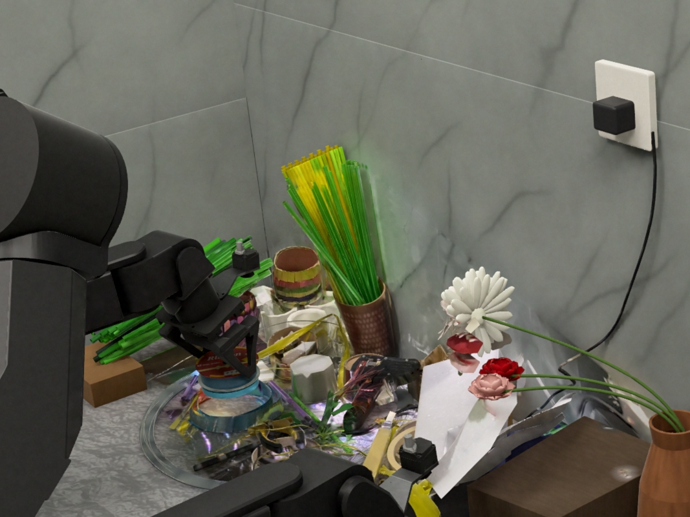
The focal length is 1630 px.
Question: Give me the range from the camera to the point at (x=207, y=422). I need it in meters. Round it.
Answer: 2.1m

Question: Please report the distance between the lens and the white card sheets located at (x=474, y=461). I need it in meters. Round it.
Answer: 1.7m

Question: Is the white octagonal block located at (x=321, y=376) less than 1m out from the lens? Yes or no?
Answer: no

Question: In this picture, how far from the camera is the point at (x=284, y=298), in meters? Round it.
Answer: 2.3m

